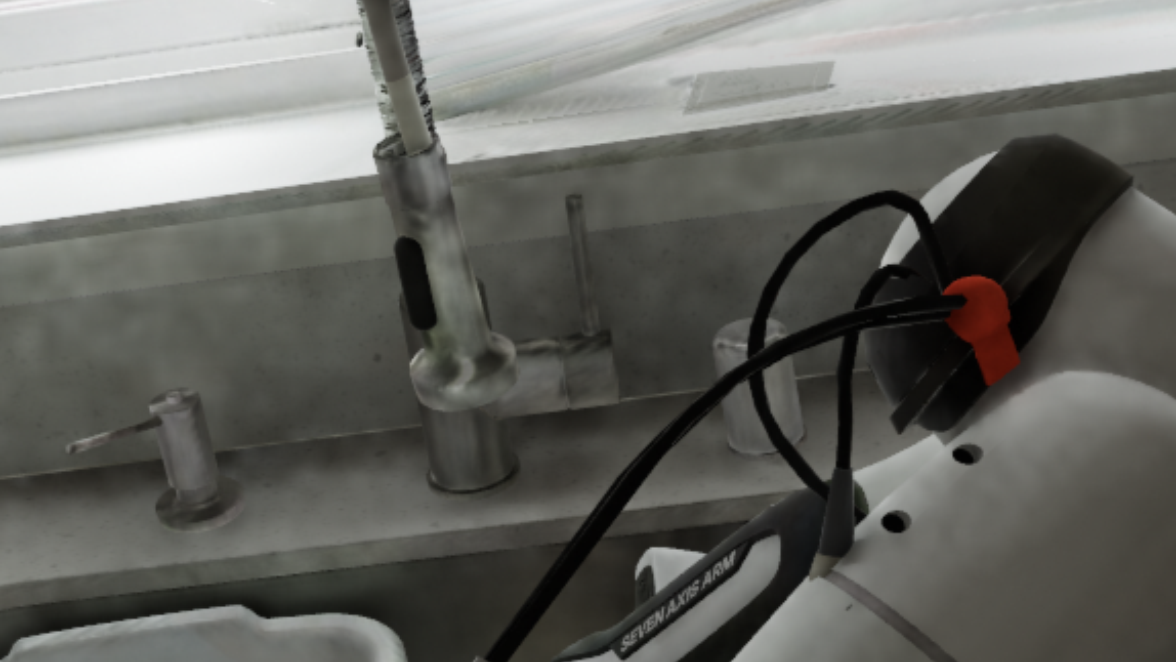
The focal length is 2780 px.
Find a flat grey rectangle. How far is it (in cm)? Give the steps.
Location: (714, 85)
Edges: (688, 95), (833, 70)
Apparent span = sqrt((833 - 688)^2 + (95 - 70)^2) = 147 px
Actual span ≈ 8.1 cm
Depth = focal length * actual span / apparent span = 2780 * 8.1 / 147 = 153.2 cm
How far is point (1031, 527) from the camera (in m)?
0.77
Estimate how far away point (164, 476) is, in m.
1.65
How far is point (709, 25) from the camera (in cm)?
152.8
